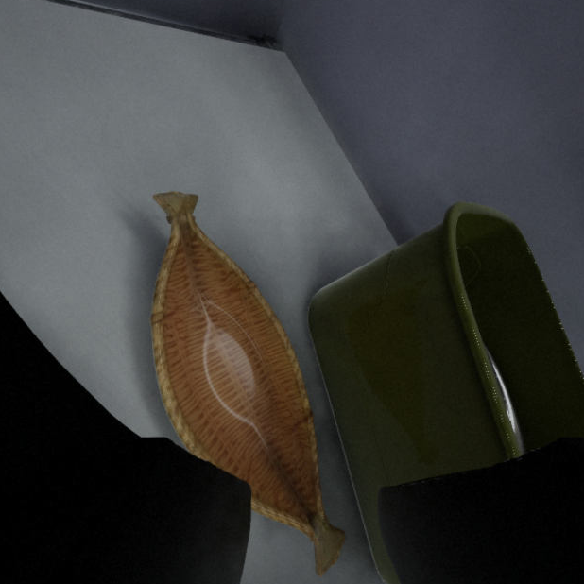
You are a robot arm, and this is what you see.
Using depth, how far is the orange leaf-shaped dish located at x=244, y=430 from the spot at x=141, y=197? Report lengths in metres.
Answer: That's roughly 0.229 m.
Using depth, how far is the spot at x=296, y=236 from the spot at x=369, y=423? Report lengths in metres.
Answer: That's roughly 0.226 m.
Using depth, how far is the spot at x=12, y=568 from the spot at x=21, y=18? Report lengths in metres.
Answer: That's roughly 0.367 m.
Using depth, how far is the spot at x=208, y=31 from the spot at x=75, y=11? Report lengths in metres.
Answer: That's roughly 0.198 m.
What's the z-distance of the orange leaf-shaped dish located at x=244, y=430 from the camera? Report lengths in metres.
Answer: The depth is 0.186 m.
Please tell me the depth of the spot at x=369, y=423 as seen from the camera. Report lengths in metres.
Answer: Around 0.191 m.
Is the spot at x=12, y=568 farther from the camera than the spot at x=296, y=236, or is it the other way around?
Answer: The spot at x=296, y=236 is further away.
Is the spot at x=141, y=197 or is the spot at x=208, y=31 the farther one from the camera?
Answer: The spot at x=208, y=31 is the farther one.
